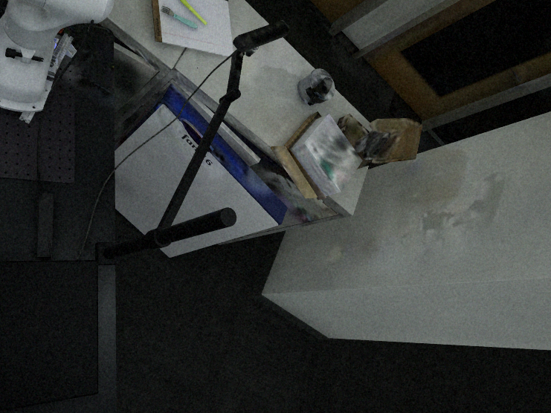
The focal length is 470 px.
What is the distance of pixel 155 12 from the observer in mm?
1504

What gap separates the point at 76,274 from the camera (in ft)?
3.784

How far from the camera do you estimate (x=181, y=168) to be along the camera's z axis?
1.789 metres

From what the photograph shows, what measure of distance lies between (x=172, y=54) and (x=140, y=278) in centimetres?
129.6

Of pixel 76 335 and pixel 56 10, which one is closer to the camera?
pixel 56 10

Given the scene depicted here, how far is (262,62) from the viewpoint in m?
1.805

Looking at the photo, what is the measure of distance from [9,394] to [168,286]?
1.503 metres

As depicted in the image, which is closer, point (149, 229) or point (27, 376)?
point (27, 376)

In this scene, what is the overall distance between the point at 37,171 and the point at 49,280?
27.6 cm

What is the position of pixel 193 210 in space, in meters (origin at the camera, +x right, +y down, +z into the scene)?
(-0.349, 0.017, 1.998)

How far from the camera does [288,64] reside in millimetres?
1891

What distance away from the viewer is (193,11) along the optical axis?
158.5cm

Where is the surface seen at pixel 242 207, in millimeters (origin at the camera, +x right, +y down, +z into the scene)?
(-128, 4, 1791)

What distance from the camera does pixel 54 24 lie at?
0.963 m

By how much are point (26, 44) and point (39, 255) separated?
1.630 feet

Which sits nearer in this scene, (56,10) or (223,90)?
(56,10)

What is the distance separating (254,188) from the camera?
1.707m

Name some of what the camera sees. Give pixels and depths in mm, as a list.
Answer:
- dark flat slab [12, 358]: 1035 mm
- brown cardboard packaging [308, 188]: 1779 mm
